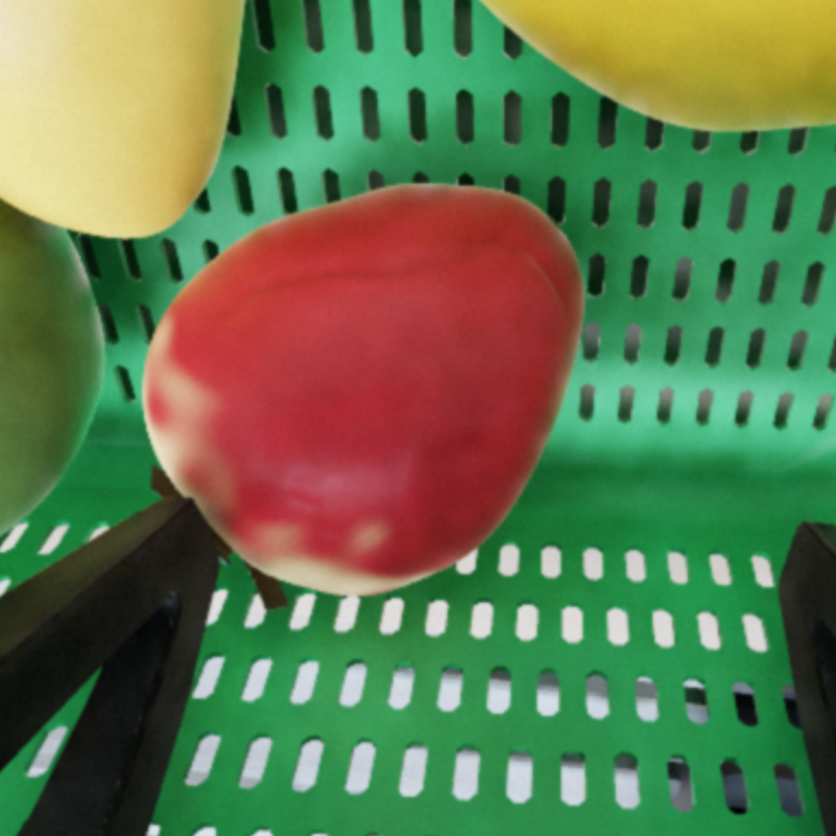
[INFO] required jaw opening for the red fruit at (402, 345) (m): 0.053
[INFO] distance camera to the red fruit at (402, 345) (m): 0.084
